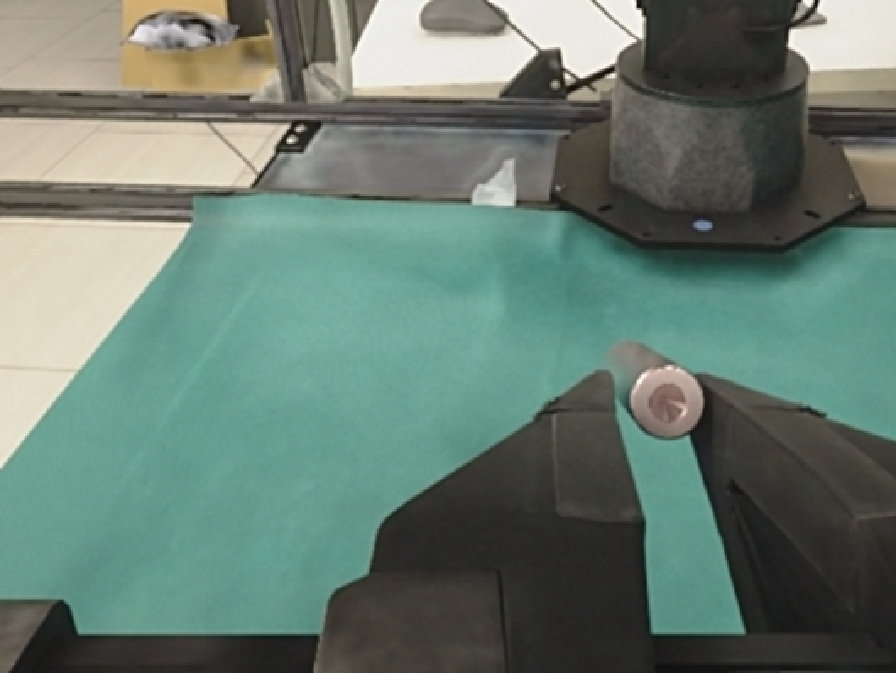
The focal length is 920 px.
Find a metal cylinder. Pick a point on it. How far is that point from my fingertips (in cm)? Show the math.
Where the fingertips would meet: at (649, 388), depth: about 16.3 cm
Metal cylinder: at (651, 401), depth: about 14.5 cm
Ahead = object depth - fingertip depth = 14.5 - 16.3 = -1.8 cm
Right of the fingertips: about -0.2 cm
Down from the fingertips: about 0.0 cm
Total distance = sqrt(ahead^2 + right^2 + down^2) = sqrt((-1.8)^2 + (-0.2)^2 + 0.0^2) = 1.8 cm
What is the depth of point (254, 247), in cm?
61.4
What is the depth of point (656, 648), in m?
0.084
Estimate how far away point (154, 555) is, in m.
0.401
